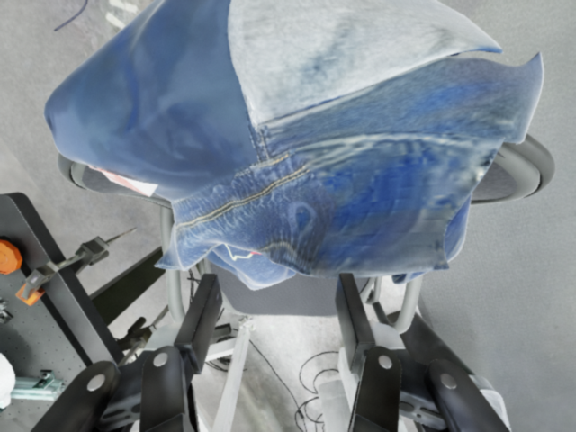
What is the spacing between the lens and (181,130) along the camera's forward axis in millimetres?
138

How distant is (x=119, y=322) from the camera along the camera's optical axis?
1.357 metres

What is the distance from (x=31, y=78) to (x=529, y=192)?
66.15 inches

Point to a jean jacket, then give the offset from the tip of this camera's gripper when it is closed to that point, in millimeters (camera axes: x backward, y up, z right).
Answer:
(371, 165), offset (-7, 65, 54)

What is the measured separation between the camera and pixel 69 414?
6.6 cm

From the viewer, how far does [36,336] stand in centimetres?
45.4

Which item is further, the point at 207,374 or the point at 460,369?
the point at 207,374

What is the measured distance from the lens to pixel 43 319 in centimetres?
44.2

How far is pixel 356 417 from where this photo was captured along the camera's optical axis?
0.062 metres

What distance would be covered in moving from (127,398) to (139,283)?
77.1cm

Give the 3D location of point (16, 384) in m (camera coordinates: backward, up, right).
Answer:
(-0.475, -0.348, -0.559)

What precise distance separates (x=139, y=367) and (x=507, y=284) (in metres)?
1.715

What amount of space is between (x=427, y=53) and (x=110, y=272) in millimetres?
1604

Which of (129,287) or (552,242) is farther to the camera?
(552,242)

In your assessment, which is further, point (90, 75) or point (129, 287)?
point (129, 287)

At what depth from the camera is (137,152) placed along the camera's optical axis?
0.144m

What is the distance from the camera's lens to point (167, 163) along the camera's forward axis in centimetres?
15.5

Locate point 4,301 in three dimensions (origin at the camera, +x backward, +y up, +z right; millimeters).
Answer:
(-433, -160, -532)
